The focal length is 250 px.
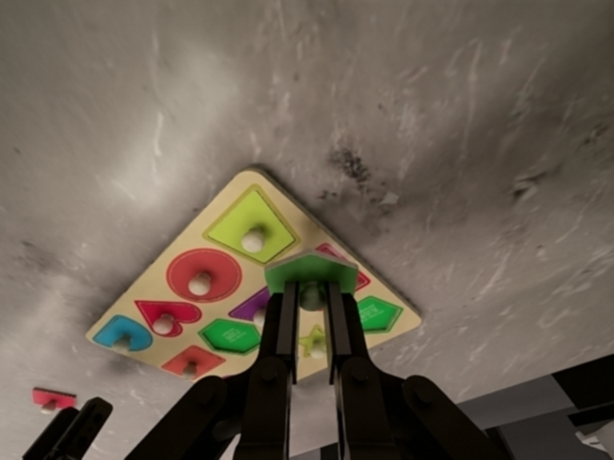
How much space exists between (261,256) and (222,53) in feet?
0.35

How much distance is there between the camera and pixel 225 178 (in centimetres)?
13.5

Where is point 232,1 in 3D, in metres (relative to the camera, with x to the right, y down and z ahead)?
(-0.028, -0.086, 0.094)

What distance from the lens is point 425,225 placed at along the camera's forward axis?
0.15m

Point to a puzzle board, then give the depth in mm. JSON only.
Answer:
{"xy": [209, 332], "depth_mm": 213}

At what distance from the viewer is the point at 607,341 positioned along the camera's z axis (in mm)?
223

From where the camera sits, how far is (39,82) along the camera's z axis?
0.11m

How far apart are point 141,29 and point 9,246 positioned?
0.557 feet

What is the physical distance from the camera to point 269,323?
0.10m

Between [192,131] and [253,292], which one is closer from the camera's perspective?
[192,131]

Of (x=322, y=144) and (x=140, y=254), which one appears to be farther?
(x=140, y=254)

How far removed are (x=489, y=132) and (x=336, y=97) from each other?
0.08 meters

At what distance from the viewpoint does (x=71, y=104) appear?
0.376ft

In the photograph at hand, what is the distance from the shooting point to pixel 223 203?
0.14 metres

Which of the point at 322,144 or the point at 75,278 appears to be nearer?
the point at 322,144

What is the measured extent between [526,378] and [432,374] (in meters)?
0.10

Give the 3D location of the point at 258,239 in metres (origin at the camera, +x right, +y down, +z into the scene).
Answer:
(-0.027, 0.005, 0.138)

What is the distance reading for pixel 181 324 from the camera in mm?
201
